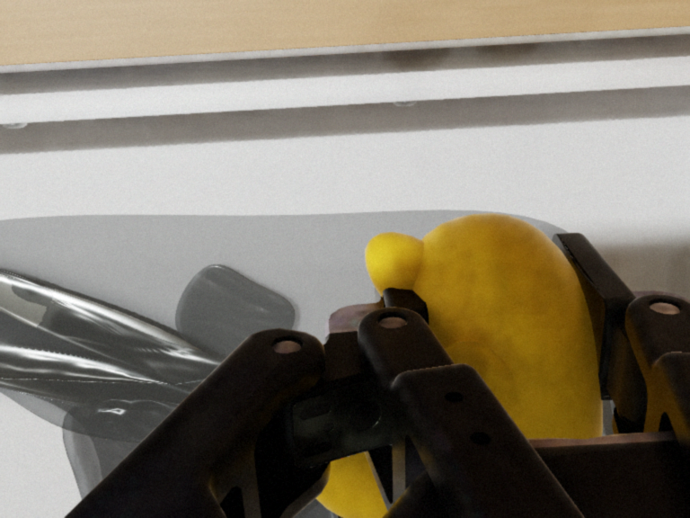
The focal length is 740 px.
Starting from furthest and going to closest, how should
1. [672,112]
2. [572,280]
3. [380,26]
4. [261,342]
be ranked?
[672,112] → [380,26] → [572,280] → [261,342]

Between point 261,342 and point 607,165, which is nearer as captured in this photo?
point 261,342

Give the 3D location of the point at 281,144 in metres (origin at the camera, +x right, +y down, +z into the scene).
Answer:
(-0.025, -0.046, 0.295)

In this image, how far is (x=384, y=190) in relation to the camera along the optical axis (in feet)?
0.98

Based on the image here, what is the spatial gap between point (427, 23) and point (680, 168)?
0.15m

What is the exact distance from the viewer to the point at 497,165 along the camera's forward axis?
29.8 cm

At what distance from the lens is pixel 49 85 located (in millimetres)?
239

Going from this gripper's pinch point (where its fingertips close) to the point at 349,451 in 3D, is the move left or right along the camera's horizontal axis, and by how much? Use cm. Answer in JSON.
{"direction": "left", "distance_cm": 3.0}

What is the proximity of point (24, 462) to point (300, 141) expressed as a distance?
0.609 feet

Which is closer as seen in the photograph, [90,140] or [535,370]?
[535,370]

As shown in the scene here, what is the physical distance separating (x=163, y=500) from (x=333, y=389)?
3.8 centimetres

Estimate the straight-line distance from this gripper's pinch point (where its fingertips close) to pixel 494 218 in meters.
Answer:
0.03

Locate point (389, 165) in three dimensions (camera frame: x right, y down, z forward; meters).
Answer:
(0.018, -0.038, 0.297)

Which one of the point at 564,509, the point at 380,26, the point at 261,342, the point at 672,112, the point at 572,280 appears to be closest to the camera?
the point at 564,509

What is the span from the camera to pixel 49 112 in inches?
9.49

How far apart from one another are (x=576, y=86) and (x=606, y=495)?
0.18 meters

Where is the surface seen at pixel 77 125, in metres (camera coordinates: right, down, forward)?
(-0.107, -0.053, 0.293)

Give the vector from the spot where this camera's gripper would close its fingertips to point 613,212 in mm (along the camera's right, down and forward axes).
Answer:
(80, -23, 130)

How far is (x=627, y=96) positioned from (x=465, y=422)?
9.42 inches

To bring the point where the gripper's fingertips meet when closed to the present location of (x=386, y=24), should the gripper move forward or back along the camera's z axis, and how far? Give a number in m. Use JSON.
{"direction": "forward", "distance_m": 0.034}

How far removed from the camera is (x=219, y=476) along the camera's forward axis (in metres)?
0.10

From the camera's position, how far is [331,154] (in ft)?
0.97

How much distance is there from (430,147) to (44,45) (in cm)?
15.0

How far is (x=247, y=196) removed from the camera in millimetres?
299

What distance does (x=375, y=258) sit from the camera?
145 millimetres

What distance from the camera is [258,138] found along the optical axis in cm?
29.5

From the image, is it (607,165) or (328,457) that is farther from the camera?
(607,165)
